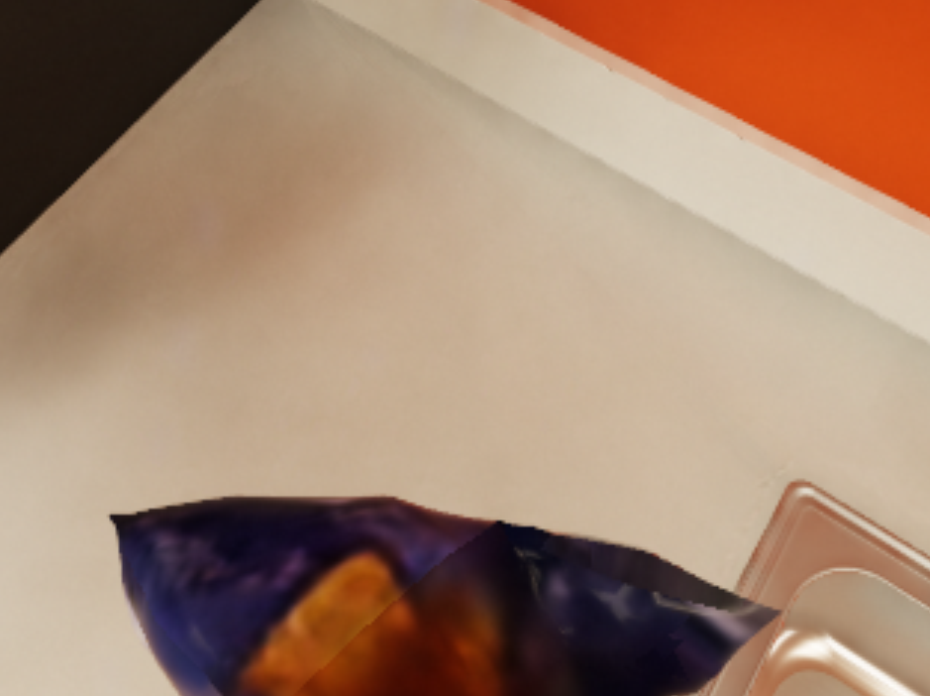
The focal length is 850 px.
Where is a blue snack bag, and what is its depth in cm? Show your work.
Position in the image: (509, 649)
Edge pixels: (151, 657), (733, 657)
Size in pixels = 733 − 151 = 582 px
True size ≈ 9.9 cm
Distance from the camera = focal length × true size ÷ size in pixels = 850 × 9.9 ÷ 582 = 14.5 cm
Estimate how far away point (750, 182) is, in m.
0.537
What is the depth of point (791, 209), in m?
0.534
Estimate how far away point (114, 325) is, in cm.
56.6
